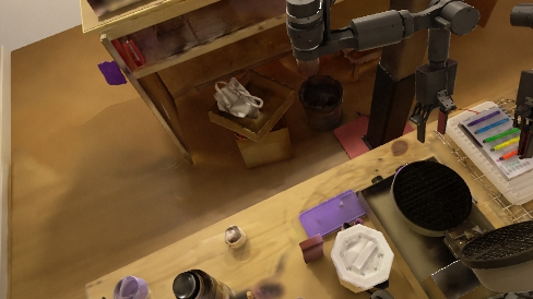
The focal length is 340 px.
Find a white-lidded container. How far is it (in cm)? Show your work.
Location: (370, 256)
Endpoints: (331, 253), (392, 264)
Size in pixels = √((392 − 331)² + (264 − 253)²) = 62 px
Real size ≈ 13.5 cm
Distance from the camera = focal length × real size / size in pixels = 340 × 13.5 / 62 = 74.0 cm
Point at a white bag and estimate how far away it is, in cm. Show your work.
Location: (234, 98)
Endpoints: (217, 91), (262, 105)
Size in pixels = √((262 − 217)² + (105 − 91)²) = 47 px
Real size ≈ 25.4 cm
Distance from the camera = focal length × real size / size in pixels = 340 × 25.4 / 47 = 183.7 cm
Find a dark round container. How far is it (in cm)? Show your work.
Location: (318, 108)
Endpoints: (320, 75), (320, 128)
Size in pixels = 128 − 75 = 53 px
Real size ≈ 36.4 cm
Distance from the camera = focal length × real size / size in pixels = 340 × 36.4 / 53 = 233.5 cm
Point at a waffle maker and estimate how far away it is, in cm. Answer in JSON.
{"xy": [441, 241], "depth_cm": 88.6}
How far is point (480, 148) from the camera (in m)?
1.032
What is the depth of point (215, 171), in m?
2.333
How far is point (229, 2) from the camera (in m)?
1.941
